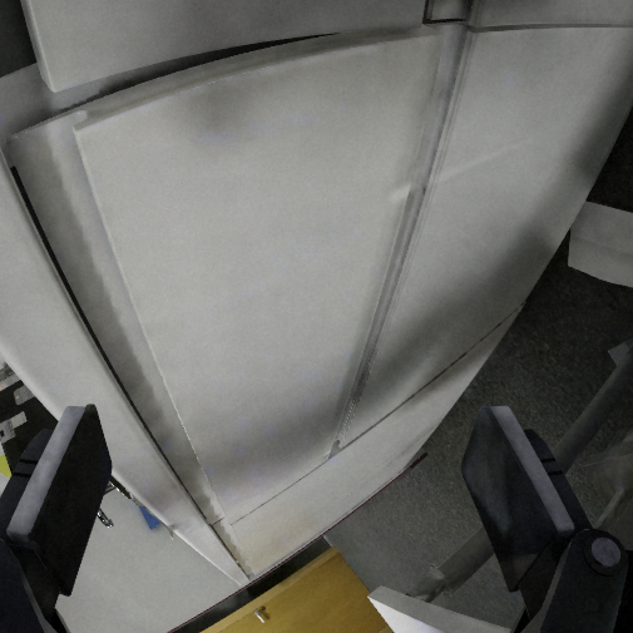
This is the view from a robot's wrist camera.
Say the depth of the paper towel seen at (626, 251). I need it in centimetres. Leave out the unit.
75.0

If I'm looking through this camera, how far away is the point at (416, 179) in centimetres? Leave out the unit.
30.1

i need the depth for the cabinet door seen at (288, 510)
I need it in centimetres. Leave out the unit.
79.7

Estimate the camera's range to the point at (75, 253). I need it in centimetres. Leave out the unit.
16.6

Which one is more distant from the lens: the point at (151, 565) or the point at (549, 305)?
point at (151, 565)

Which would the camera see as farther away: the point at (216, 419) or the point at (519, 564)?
point at (216, 419)

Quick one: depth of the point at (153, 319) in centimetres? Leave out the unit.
20.4

